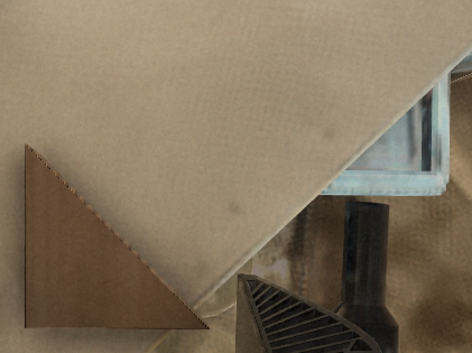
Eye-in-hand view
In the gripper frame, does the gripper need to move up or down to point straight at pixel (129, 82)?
Up.
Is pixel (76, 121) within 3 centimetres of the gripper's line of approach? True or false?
False.
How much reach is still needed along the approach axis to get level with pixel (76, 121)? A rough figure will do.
Approx. 0.04 metres.
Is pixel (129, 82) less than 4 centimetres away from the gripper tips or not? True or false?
False.
